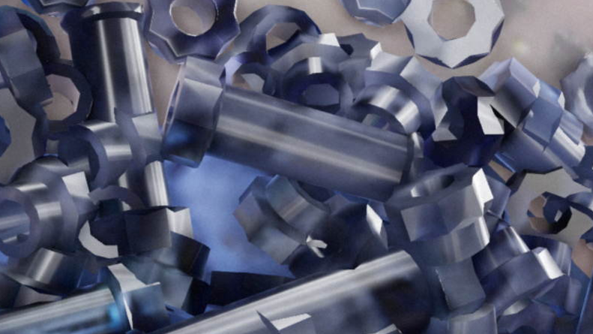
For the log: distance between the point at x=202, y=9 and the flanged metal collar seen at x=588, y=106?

8.1 cm

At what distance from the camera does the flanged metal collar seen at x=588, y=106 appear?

30.8 cm

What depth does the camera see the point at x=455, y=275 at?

27.1 cm

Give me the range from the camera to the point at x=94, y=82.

27.5 cm

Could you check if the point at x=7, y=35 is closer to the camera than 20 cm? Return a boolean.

false

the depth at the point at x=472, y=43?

27.4 cm

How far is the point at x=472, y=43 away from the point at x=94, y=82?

6.8 cm

